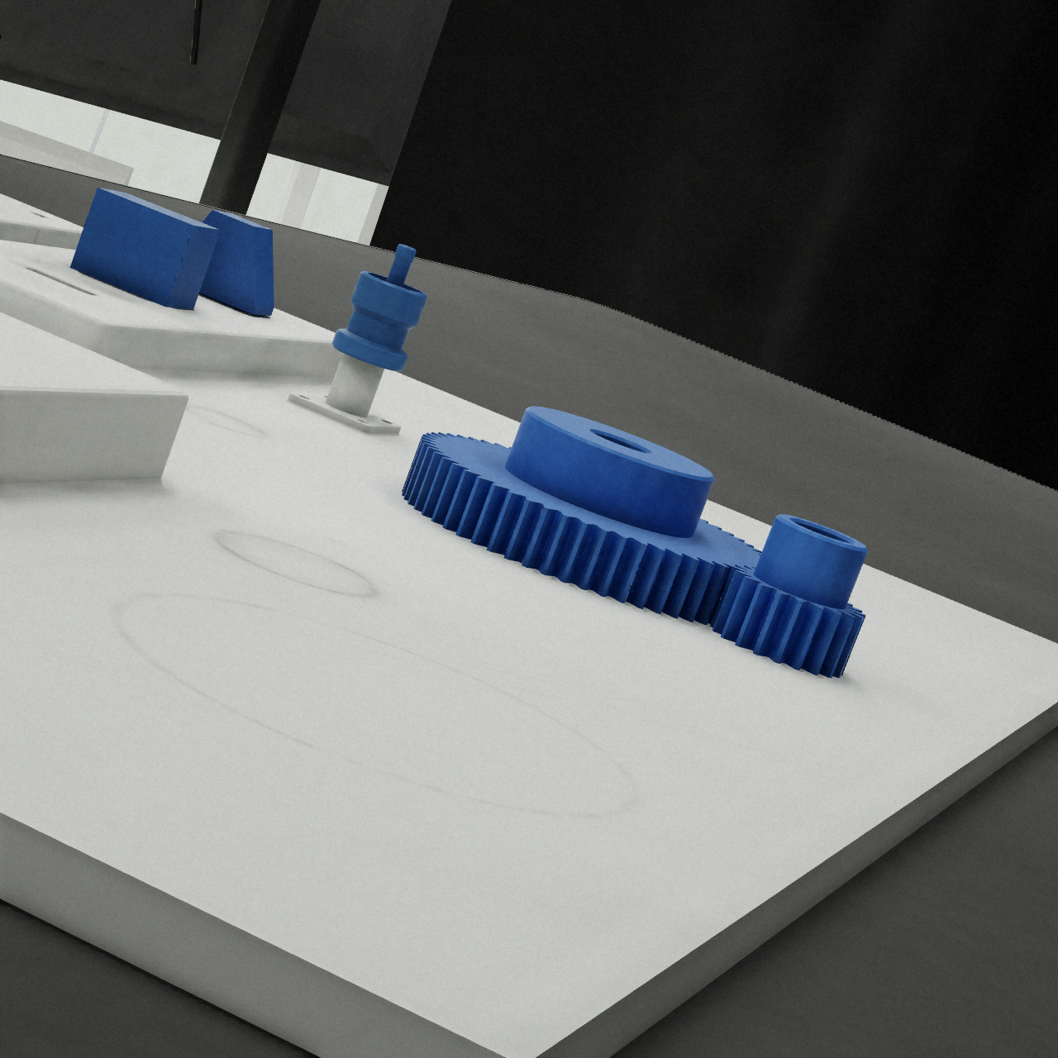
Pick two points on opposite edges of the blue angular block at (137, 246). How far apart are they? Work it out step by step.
Real size ≈ 2.4 cm
Edge pixels: (84, 225), (205, 273)
Apparent size = √((205 − 84)² + (273 − 225)²) = 130 px
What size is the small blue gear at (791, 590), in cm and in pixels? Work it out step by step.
Real size ≈ 2.2 cm
Edge pixels: (732, 567), (864, 619)
Apparent size = √((864 − 732)² + (619 − 567)²) = 142 px
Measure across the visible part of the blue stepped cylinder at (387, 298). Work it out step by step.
Real size ≈ 2.3 cm
Edge pixels: (365, 361), (407, 246)
Apparent size = √((407 − 365)² + (361 − 246)²) = 122 px
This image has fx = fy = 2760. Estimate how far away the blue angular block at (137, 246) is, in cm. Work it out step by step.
Depth = focal length × real size ÷ apparent size = 2760 × 2.4 ÷ 130 = 51.0 cm
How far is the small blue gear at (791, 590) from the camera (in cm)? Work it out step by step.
Depth = focal length × real size ÷ apparent size = 2760 × 2.2 ÷ 142 = 42.8 cm
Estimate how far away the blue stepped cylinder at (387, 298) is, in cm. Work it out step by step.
Depth = focal length × real size ÷ apparent size = 2760 × 2.3 ÷ 122 = 52.0 cm
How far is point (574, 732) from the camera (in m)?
0.33
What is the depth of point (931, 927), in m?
0.33
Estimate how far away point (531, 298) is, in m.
1.09
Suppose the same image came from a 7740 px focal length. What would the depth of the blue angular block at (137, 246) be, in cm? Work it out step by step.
Depth = focal length × real size ÷ apparent size = 7740 × 2.4 ÷ 130 = 142.9 cm
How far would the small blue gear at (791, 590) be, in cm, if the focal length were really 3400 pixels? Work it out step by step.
Depth = focal length × real size ÷ apparent size = 3400 × 2.2 ÷ 142 = 52.7 cm
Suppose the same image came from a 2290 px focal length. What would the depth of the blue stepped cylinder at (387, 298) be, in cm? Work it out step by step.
Depth = focal length × real size ÷ apparent size = 2290 × 2.3 ÷ 122 = 43.2 cm
